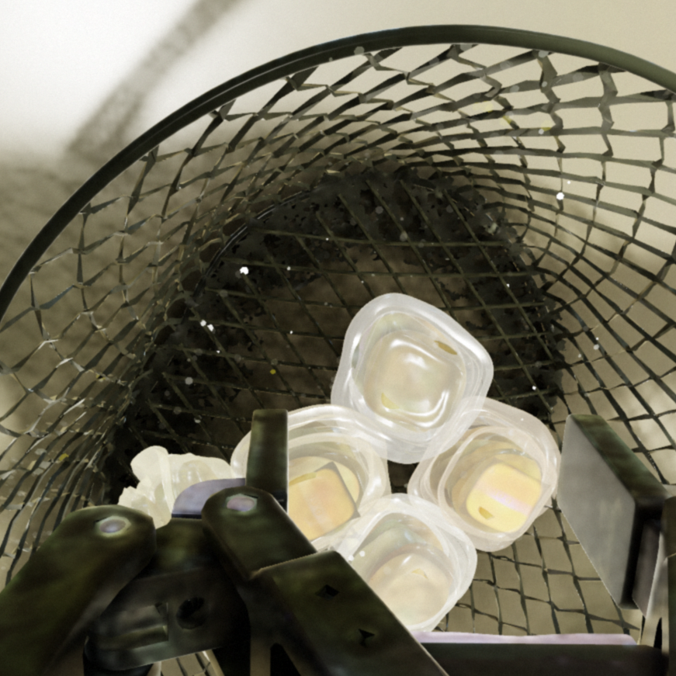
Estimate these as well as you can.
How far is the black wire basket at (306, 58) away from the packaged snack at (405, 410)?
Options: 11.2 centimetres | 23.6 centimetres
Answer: 11.2 centimetres
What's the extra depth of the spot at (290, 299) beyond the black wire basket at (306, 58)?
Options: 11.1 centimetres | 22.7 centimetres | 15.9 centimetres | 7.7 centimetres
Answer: 11.1 centimetres
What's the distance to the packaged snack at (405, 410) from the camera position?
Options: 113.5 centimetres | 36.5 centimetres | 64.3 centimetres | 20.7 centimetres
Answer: 20.7 centimetres
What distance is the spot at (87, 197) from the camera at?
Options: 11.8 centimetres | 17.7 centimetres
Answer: 11.8 centimetres
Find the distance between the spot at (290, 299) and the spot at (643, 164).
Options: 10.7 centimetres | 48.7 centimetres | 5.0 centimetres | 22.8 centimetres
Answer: 10.7 centimetres
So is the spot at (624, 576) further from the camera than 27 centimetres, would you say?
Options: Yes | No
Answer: No
